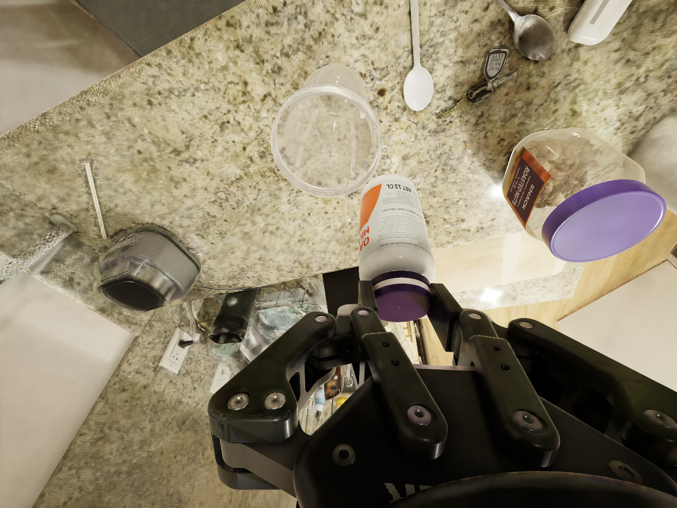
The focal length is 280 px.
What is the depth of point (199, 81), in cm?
39.4
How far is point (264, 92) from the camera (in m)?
0.400
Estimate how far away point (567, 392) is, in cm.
9.7
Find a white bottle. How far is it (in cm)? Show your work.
Pixel: (382, 212)
Edge pixels: (359, 232), (427, 233)
Size in the image = √((427 − 359)² + (233 − 232)²) = 68 px
Actual size ≈ 4.6 cm
Depth = focal length × actual size ÷ size in the image = 280 × 4.6 ÷ 68 = 18.9 cm
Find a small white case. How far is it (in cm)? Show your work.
Pixel: (603, 11)
Edge pixels: (581, 6), (612, 28)
Size in the image = √((612 − 581)² + (28 − 6)²) = 38 px
Actual size ≈ 4.4 cm
Depth = focal length × actual size ÷ size in the image = 280 × 4.4 ÷ 38 = 32.4 cm
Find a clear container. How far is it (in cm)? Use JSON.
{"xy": [348, 138], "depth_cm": 37.2}
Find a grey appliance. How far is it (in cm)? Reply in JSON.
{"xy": [133, 282], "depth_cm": 54.2}
